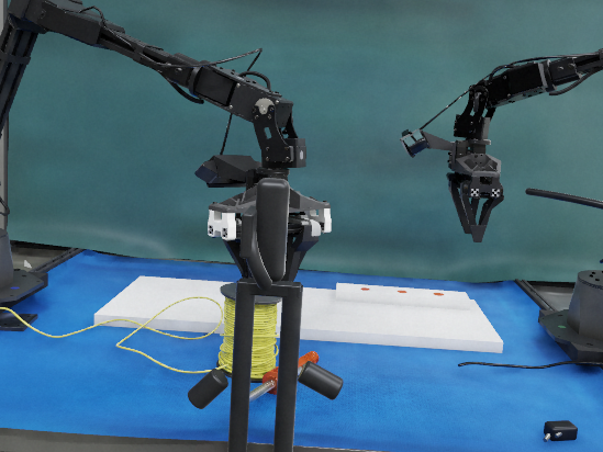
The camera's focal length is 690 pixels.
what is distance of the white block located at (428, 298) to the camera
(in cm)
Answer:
approx. 109.9 cm
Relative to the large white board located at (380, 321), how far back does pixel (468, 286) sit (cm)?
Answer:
approx. 30.8 cm
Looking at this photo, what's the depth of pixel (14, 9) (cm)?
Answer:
approx. 86.0 cm
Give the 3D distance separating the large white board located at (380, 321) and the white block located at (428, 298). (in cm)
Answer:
approx. 12.7 cm
